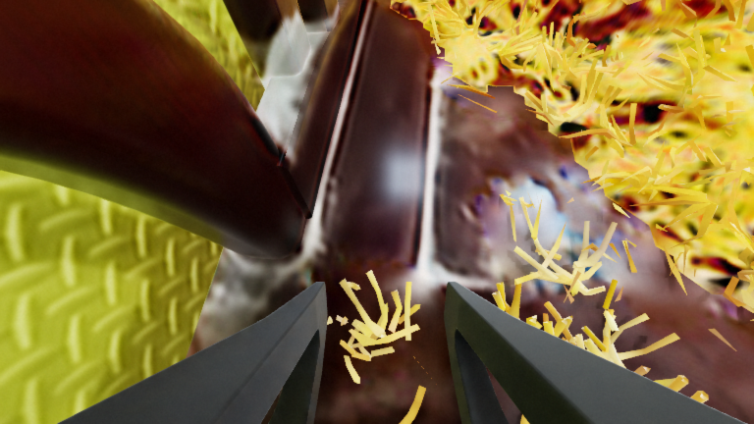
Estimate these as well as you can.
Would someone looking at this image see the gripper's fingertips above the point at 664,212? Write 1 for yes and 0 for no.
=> 0
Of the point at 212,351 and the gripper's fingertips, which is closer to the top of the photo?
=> the gripper's fingertips
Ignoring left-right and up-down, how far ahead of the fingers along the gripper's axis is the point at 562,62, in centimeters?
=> 7.7 cm
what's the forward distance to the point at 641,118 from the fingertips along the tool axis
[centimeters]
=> 4.7 cm
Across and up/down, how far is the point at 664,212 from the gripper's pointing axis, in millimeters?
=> right: 96 mm; up: 20 mm
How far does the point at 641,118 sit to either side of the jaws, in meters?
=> right: 0.097 m
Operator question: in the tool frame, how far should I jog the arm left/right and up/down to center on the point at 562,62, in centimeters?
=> right: 7.8 cm; up: 6.7 cm
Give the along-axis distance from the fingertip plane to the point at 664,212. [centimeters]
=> 2.2 cm
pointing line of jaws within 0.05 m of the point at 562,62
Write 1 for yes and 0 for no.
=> 0
